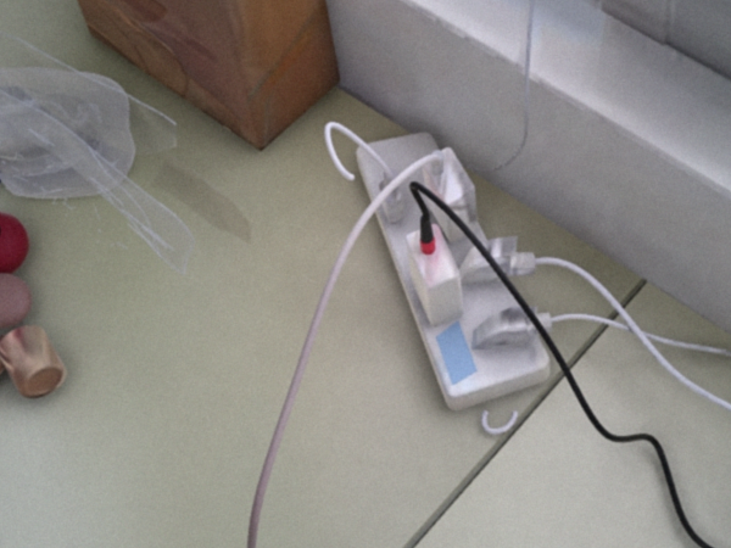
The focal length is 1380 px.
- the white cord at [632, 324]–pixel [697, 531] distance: 13.1 centimeters
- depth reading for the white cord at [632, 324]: 85.2 centimeters
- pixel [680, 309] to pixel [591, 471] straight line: 13.1 centimeters
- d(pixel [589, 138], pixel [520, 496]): 22.5 centimeters
